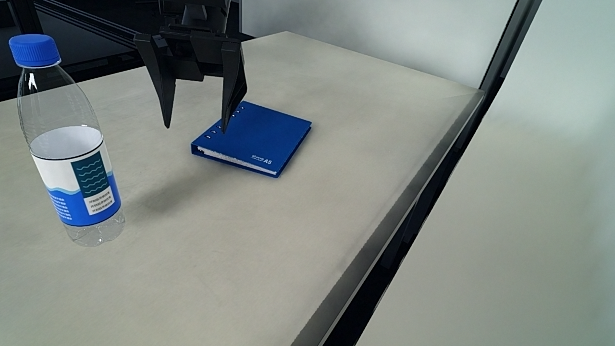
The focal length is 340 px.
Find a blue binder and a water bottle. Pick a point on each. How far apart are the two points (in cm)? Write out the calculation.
Blue binder: pixel (253, 125), depth ≈ 62.9 cm
Water bottle: pixel (74, 126), depth ≈ 31.1 cm
Gap in the image plane ≈ 12.2 cm
Depth gap = 62.9 - 31.1 = 31.8 cm
Total distance = √(gap in the image plane² + depth gap²) = √(12.2² + 31.8²) = 34.1 cm
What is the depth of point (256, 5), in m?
1.29
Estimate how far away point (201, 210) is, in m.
0.46
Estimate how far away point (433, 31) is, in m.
0.99
